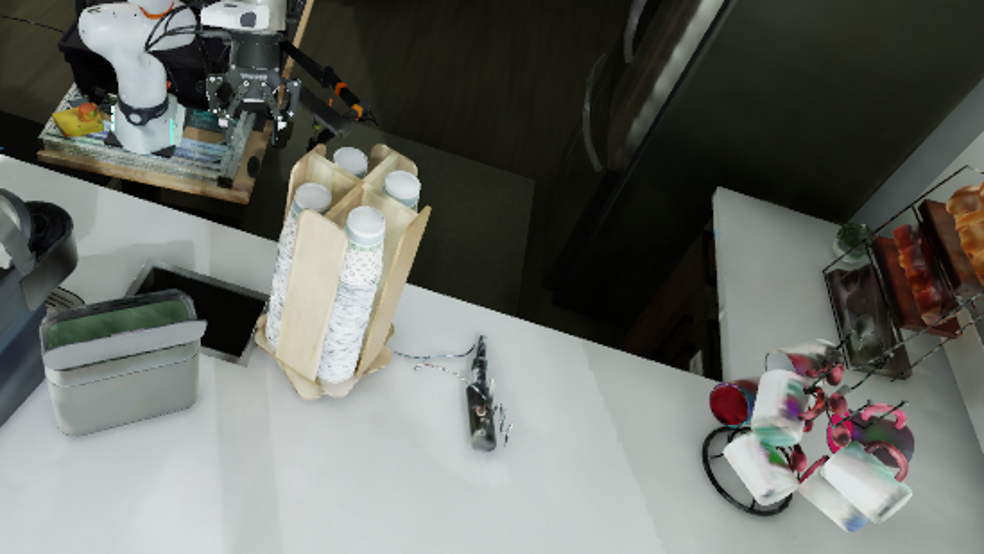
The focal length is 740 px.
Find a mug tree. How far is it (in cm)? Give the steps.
Location: (855, 447)
Opposite edges: (784, 348), (825, 514)
Span in the image = sqrt((825 - 784)^2 + (514 - 348)^2) = 171 px
Physical span: about 31.4 cm
Distance from the camera = focal length * physical span / span in the image = 740 * 31.4 / 171 = 135.9 cm
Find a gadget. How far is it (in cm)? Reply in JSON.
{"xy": [479, 364], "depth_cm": 157.0}
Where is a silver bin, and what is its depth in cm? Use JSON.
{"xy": [135, 364], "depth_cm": 121.3}
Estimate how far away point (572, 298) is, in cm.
291.8
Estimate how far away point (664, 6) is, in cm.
240.4
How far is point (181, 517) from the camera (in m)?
1.257
